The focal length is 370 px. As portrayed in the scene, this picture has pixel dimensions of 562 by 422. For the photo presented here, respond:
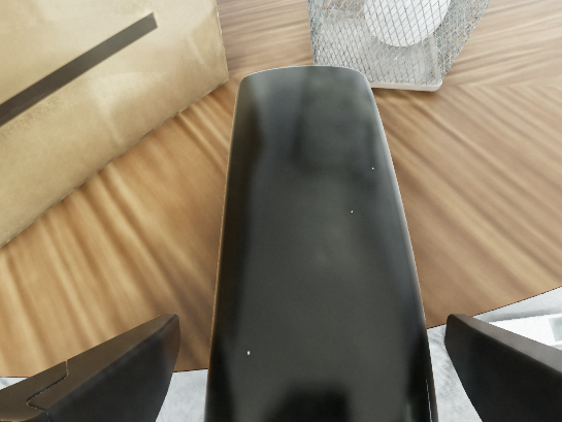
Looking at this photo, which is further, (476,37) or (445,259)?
(476,37)

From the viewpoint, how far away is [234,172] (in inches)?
5.13

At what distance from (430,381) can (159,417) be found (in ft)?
1.800

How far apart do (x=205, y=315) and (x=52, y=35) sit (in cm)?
10.9

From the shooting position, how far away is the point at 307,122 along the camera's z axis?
0.457 ft

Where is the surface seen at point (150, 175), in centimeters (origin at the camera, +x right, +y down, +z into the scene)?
(-6.0, -1.6, 16.8)

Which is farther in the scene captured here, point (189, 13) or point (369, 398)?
point (189, 13)

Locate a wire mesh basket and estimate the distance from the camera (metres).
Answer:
(395,67), 0.201 metres

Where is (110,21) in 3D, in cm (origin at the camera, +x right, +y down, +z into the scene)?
(-6.3, -7.0, 13.7)

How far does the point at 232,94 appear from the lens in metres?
0.198

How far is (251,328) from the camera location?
0.319 feet

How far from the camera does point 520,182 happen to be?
160mm

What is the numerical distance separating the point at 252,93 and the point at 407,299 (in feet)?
0.332

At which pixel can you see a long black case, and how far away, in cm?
(283, 379), 8.9 cm

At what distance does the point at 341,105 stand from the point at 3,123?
0.121 m

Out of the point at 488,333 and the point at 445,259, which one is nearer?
the point at 488,333

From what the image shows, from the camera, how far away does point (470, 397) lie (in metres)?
0.090

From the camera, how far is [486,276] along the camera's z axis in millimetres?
136

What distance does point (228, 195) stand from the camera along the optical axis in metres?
0.126
